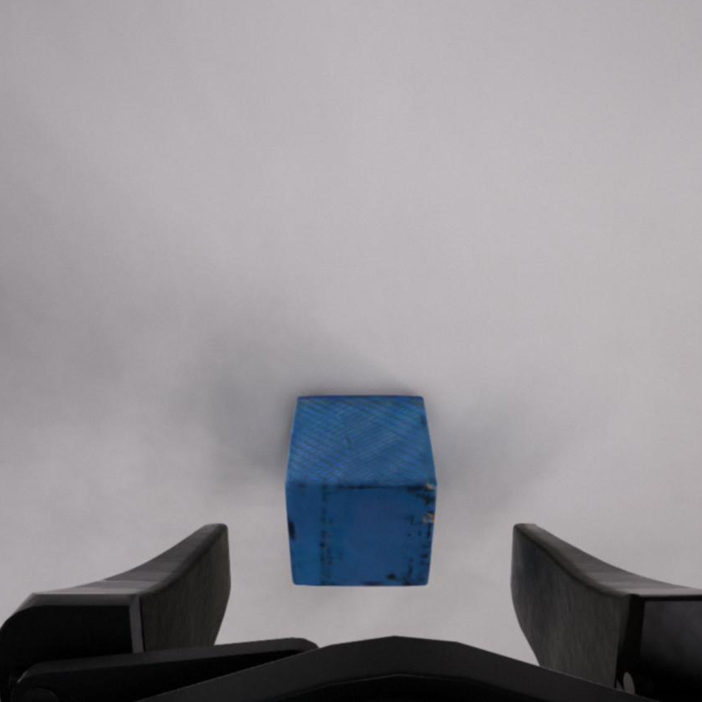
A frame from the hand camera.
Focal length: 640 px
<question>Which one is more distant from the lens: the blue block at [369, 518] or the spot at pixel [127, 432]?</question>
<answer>The spot at pixel [127, 432].</answer>
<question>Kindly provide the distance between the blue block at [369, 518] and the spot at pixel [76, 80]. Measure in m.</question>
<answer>0.161m.</answer>
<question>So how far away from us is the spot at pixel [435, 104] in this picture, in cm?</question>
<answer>19.2cm.</answer>
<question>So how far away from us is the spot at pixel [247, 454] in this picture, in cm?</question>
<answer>26.0cm.</answer>
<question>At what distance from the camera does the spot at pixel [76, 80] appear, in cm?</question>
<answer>18.9cm.</answer>
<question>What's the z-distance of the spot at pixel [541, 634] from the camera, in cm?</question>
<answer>15.4cm.</answer>
